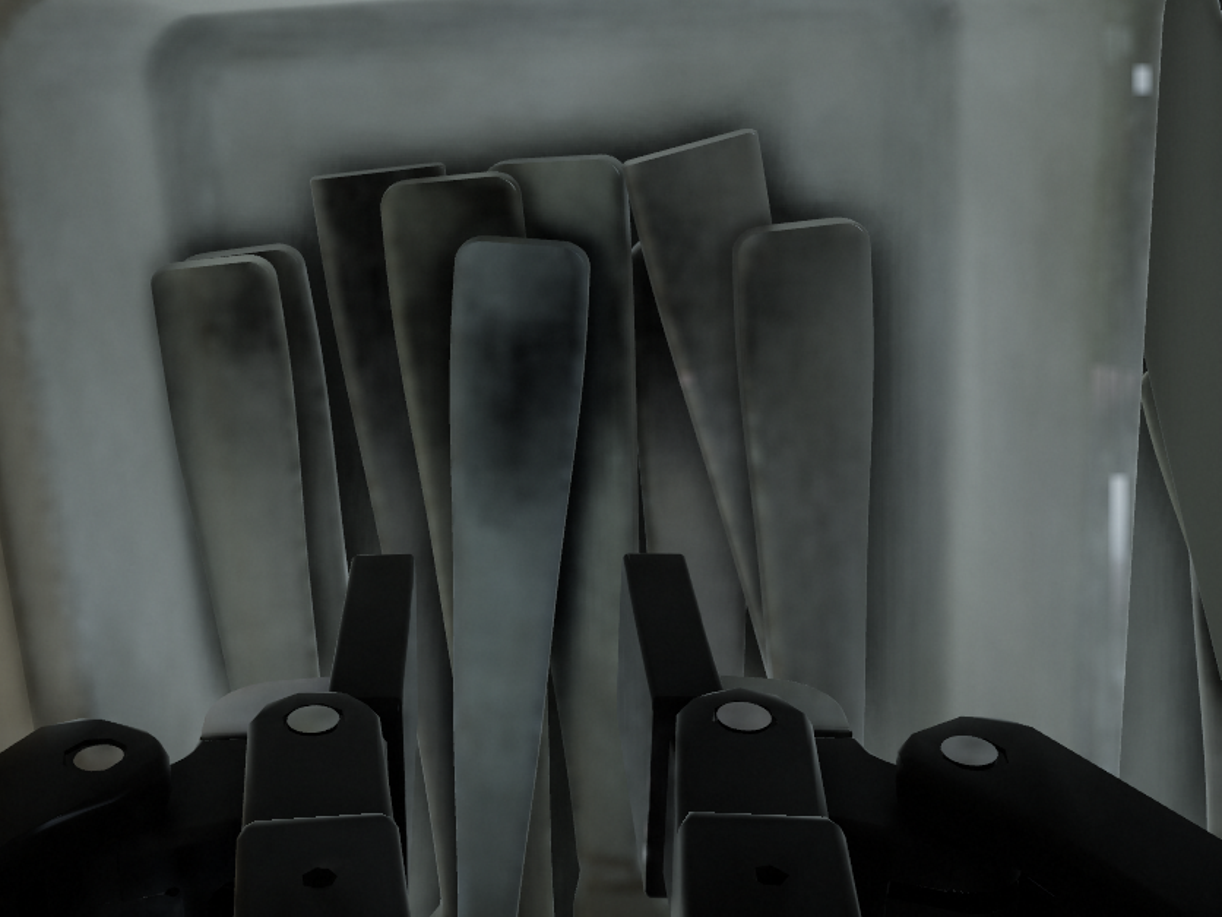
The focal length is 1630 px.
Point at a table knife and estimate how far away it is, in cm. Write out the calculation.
Pixel: (785, 372)
Edges: (750, 484), (869, 481)
Size in pixels = √((869 − 750)² + (484 − 481)²) = 119 px
Physical size ≈ 1.6 cm
Depth = focal length × physical size / size in pixels = 1630 × 1.6 / 119 = 21.9 cm
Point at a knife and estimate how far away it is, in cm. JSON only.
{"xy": [507, 655], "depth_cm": 22.6}
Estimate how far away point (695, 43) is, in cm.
21.2
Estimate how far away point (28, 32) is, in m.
0.174
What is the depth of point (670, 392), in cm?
22.2
